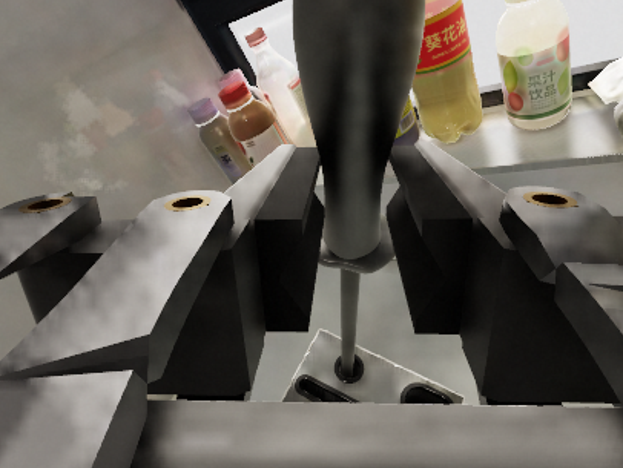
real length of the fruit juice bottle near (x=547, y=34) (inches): 5
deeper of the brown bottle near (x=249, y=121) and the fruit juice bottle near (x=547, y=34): brown bottle
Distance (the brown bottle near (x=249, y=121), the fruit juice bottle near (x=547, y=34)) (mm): 358
